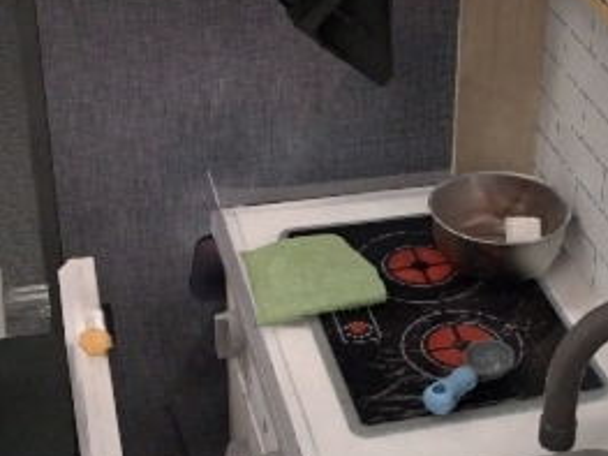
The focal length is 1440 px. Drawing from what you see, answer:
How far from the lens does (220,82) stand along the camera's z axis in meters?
1.296

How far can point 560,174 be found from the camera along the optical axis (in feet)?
3.933

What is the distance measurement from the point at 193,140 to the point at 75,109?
109 millimetres

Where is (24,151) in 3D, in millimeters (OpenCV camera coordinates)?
(-515, -142, 2719)

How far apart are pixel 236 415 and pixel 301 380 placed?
0.247 meters

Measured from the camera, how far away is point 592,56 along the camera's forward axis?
3.603 feet

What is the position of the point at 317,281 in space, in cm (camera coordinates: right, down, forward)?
(1.1, 4.2, 114.3)

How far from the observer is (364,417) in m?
1.013

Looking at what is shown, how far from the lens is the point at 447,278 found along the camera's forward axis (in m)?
1.163

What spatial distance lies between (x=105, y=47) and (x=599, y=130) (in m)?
0.437

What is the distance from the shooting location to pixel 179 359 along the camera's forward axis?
1.441 meters

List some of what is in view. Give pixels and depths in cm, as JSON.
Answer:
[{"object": "silver metal bowl", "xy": [465, 228], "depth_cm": 122.0}, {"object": "green napkin", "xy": [336, 283], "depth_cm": 113.9}, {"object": "blue handled spoon", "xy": [451, 387], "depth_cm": 101.0}]

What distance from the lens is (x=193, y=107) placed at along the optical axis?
130.3 centimetres

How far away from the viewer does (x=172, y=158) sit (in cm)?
132.5
